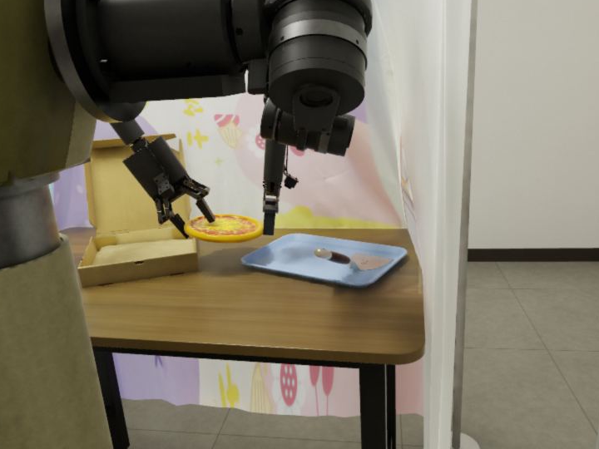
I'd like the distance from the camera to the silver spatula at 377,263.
Roughly 1.052 m.
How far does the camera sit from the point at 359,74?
Around 0.420 m.
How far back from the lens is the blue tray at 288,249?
Roughly 1.180 m.
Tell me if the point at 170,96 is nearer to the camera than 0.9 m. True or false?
true
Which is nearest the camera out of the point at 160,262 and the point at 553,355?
Closer: the point at 160,262
